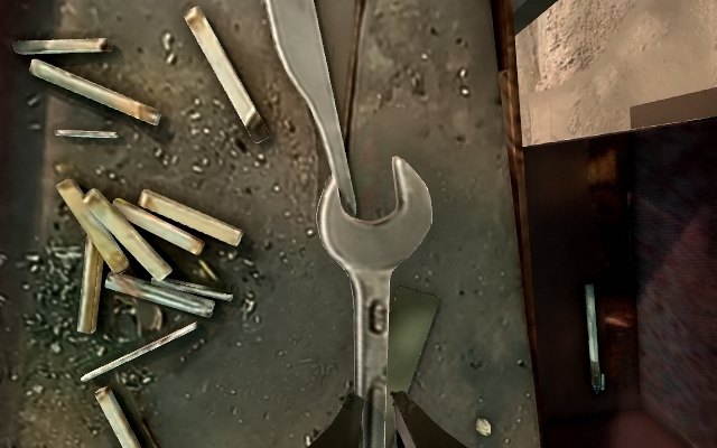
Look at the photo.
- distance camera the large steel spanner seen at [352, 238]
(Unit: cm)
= 11.6
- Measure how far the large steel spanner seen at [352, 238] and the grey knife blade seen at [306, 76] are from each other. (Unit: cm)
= 9.4
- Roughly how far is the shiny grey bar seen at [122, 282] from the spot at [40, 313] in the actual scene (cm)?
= 5.0
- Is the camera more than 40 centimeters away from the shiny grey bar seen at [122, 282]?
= No.
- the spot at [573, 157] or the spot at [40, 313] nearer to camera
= spot at [40, 313]
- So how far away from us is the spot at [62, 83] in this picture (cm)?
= 16.3
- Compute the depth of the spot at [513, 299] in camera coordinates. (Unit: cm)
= 19.0
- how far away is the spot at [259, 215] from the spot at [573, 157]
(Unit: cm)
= 36.5
